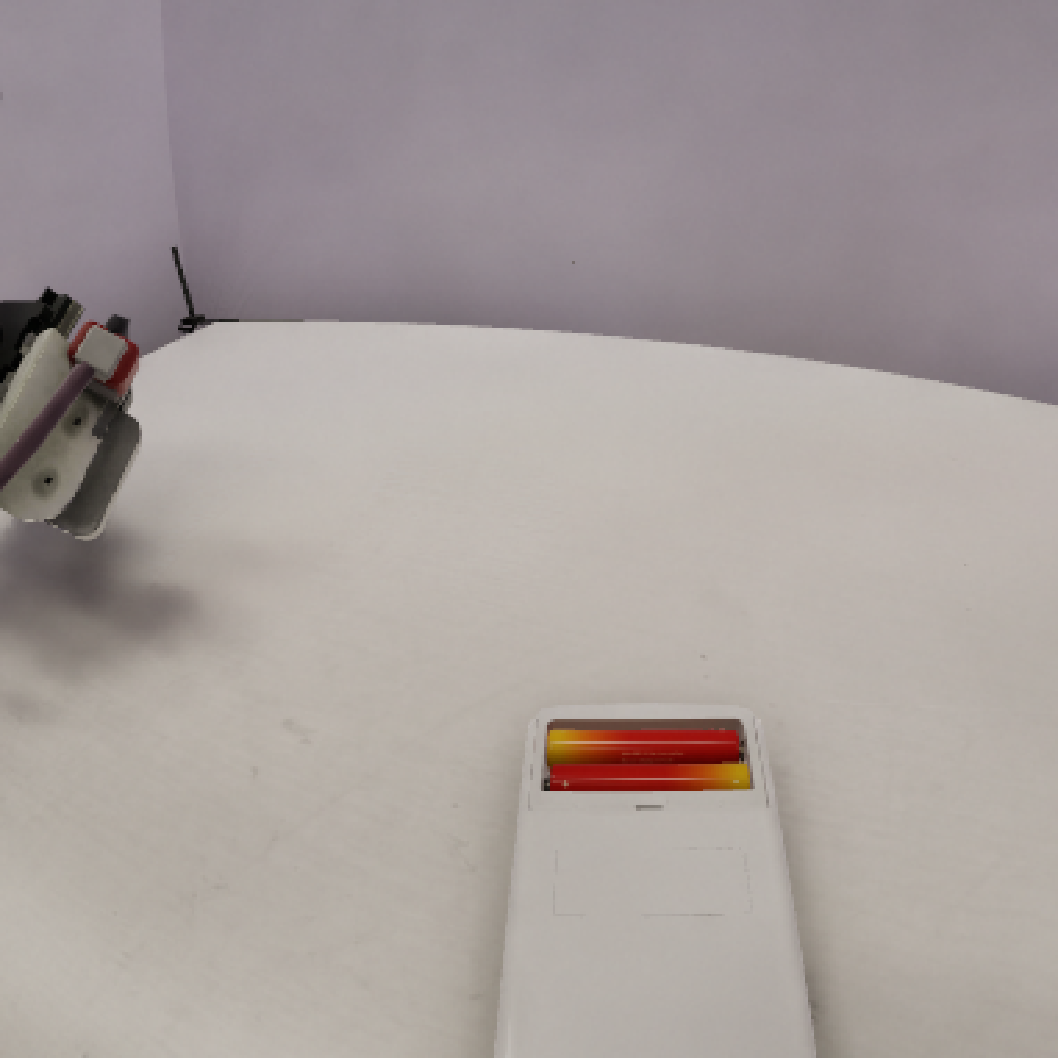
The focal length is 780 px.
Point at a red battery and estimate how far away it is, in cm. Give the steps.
Pixel: (653, 740)
Opposite edges: (547, 749), (740, 749)
Size in pixels = 740 - 547 = 193 px
Actual size ≈ 4.3 cm
Distance = focal length * actual size / size in pixels = 780 * 4.3 / 193 = 17.4 cm
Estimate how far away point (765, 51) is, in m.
0.373
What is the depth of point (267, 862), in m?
0.161
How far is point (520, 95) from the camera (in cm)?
43.1
